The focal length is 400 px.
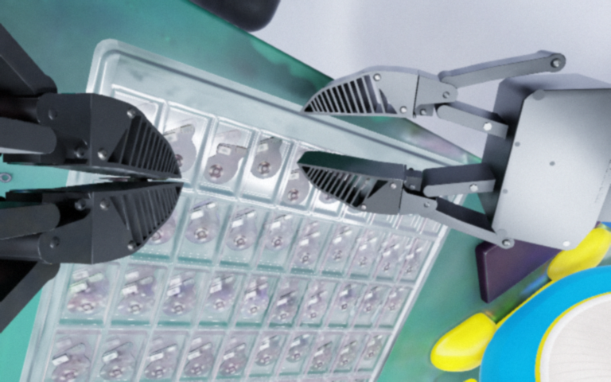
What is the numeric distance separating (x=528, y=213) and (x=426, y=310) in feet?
0.710

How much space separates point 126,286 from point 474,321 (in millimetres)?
349

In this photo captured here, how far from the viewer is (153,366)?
266mm

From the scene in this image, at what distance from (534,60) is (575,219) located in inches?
3.14

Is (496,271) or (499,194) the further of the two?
(496,271)

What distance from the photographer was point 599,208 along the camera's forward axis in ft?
0.624

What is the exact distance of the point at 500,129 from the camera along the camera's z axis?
0.652ft

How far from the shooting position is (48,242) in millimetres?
103

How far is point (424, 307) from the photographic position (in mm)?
385

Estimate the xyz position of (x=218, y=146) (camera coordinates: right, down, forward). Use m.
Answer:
(-0.050, -0.026, 0.229)

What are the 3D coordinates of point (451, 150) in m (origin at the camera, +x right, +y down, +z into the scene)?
(0.118, -0.032, 0.321)

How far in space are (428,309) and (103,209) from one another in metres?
0.340

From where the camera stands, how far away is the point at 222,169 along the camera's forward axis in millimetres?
236

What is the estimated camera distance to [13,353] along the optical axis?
0.758ft

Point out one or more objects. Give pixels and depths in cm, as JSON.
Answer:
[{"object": "small rounded plate", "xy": [216, 169], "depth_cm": 23.4}]

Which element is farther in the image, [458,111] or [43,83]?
[458,111]

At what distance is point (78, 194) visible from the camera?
0.118 metres

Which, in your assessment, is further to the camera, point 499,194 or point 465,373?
point 465,373
